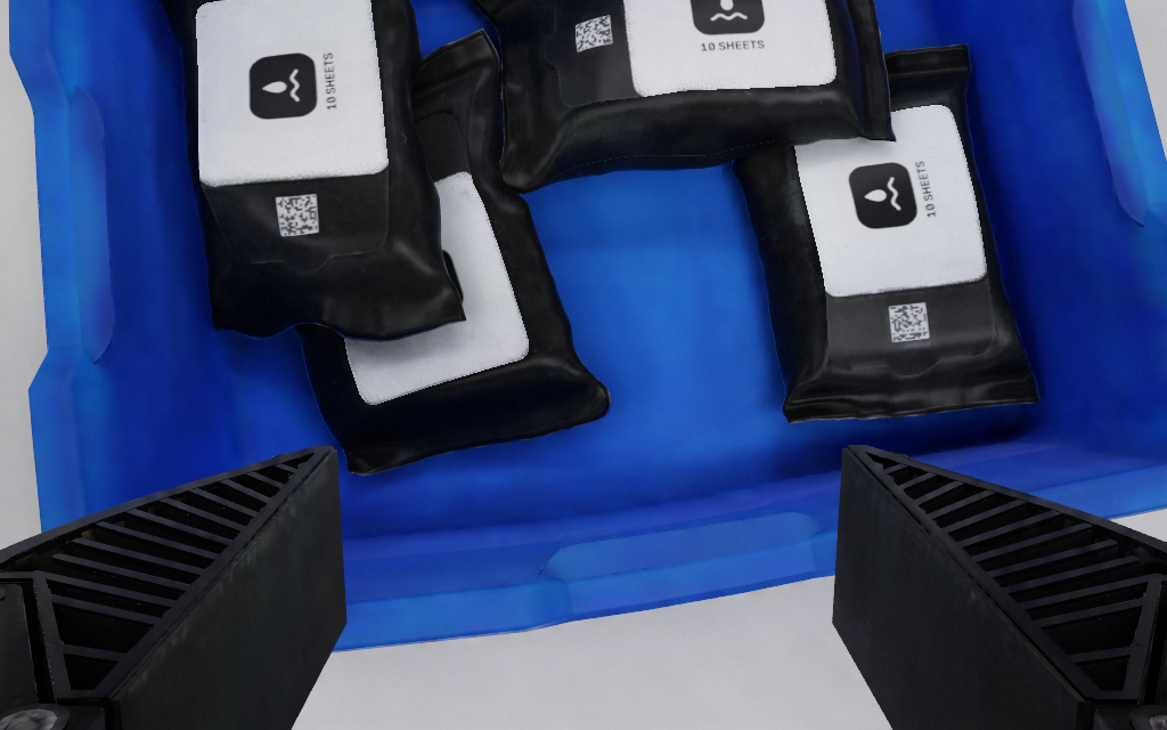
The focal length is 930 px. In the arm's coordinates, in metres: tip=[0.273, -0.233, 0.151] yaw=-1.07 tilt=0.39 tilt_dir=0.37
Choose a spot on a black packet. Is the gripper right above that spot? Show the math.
Black packet: at (856, 254)
Where the gripper would land: (556, 519)
Gap right in the image ≈ 0.095 m
Gap up in the image ≈ 0.085 m
Image right, in the arm's axes = (cos(yaw), sin(yaw)) = (cos(-1.07), sin(-1.07)) = (0.480, -0.877)
Image up, in the arm's axes = (-sin(yaw), cos(yaw)) = (0.877, 0.480)
Move = gap right * image right + gap up * image up = 0.095 * (0.480, -0.877) + 0.085 * (0.877, 0.480) = (0.120, -0.043) m
New position = tip + move = (0.273, -0.233) + (0.120, -0.043) = (0.393, -0.276) m
Length of the move = sqrt(0.120^2 + (-0.043)^2) = 0.127 m
Lined up (within 0.02 m)? 0.127 >= 0.02, so no
